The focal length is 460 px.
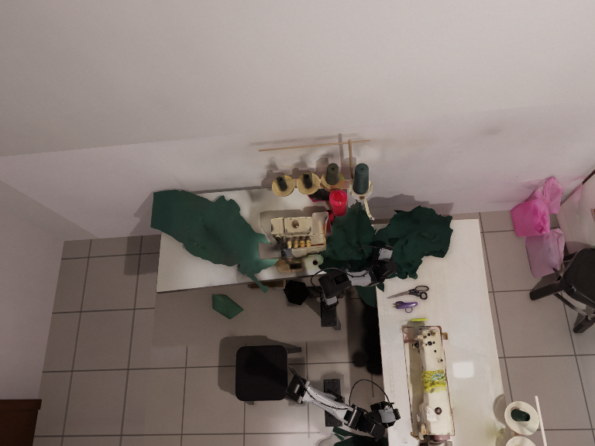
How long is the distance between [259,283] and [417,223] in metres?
0.887

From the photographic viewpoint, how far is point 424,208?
2428 millimetres

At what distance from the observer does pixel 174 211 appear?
8.604 ft

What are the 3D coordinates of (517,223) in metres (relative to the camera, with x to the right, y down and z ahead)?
(1.461, 0.003, 3.052)

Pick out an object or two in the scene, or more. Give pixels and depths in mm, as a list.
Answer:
- dark green fabric [421,214]: 2397 mm
- cream overlock machine [306,235]: 2305 mm
- cream sewing machine [424,361]: 2001 mm
- red bottle [341,210]: 2411 mm
- pink plastic bag [535,208]: 2752 mm
- black stool [582,267]: 2590 mm

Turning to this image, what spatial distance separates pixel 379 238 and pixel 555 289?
3.876 feet

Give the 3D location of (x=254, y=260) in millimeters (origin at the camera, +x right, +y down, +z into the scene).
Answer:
(-230, 201, 2468)

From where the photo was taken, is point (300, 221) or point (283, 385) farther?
point (283, 385)

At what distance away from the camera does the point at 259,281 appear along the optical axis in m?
2.454

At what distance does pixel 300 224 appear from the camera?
2316 millimetres

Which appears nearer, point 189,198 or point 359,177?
point 359,177

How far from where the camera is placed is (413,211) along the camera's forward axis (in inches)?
95.09

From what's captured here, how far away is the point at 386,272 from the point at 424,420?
669 mm

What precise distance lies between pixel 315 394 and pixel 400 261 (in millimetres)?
818

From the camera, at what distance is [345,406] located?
1.845 m

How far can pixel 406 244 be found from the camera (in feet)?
7.575

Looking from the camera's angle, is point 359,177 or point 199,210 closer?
point 359,177

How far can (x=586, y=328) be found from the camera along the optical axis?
2782 mm
